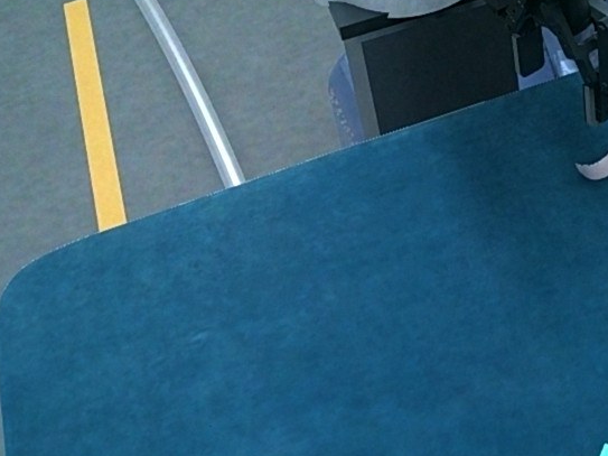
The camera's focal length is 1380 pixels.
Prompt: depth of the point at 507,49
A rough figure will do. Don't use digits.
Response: One hundred thirty centimetres

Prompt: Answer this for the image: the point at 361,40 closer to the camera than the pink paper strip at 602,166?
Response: Nope

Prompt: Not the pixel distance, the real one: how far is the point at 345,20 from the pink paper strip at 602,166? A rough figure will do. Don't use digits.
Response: Thirty-one centimetres

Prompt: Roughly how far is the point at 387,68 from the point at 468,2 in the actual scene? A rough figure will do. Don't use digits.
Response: Nine centimetres

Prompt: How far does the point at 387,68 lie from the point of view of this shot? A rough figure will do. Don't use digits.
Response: One hundred twenty-nine centimetres

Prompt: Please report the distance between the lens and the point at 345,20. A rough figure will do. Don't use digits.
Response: One hundred twenty-six centimetres

